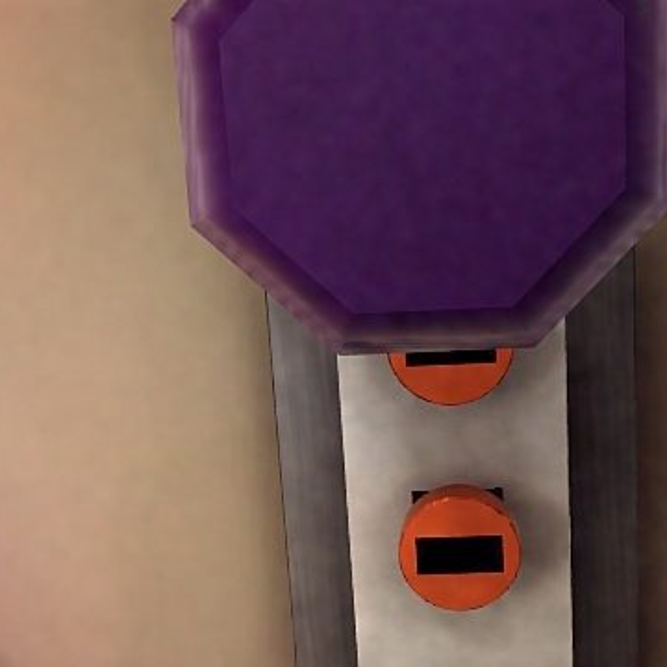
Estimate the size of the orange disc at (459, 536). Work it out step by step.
Real span ≈ 1.8 cm
Opposite edges: (459, 484), (459, 610)
Apparent span = 610 − 484 = 126 px
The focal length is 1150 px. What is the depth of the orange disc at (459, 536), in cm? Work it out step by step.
Depth = focal length × real span / apparent span = 1150 × 1.8 / 126 = 16.4 cm
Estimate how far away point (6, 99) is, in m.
0.179
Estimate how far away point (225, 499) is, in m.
0.192
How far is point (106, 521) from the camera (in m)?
0.194
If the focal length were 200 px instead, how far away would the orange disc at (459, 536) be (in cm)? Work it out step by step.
Depth = focal length × real span / apparent span = 200 × 1.8 / 126 = 2.9 cm
